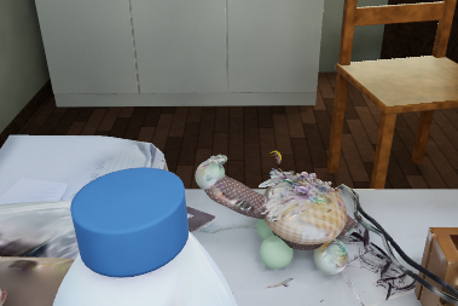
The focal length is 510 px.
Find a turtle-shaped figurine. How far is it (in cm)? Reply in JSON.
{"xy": [320, 213], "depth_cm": 44.8}
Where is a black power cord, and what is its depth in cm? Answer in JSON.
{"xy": [380, 230], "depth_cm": 46.6}
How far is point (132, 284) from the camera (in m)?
0.164
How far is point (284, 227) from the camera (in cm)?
44.9
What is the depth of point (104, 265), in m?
0.160
